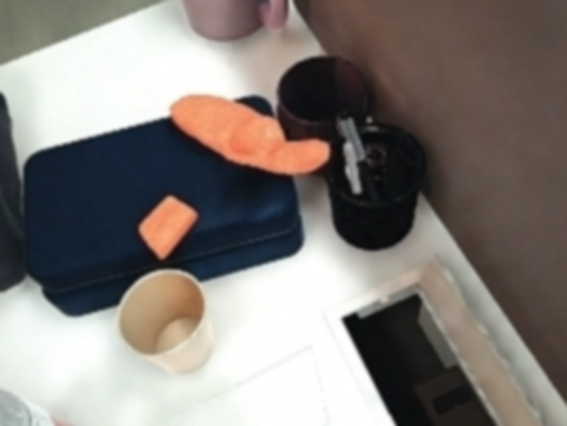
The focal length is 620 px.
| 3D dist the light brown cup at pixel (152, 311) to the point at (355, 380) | 193 mm |
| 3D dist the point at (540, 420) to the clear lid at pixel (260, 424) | 219 mm |
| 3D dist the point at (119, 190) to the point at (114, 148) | 52 mm |
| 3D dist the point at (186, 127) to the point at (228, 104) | 45 mm |
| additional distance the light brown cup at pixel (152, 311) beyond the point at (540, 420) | 89 mm |
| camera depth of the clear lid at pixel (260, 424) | 527 mm |
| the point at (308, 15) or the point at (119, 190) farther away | the point at (308, 15) |
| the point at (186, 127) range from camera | 582 mm |
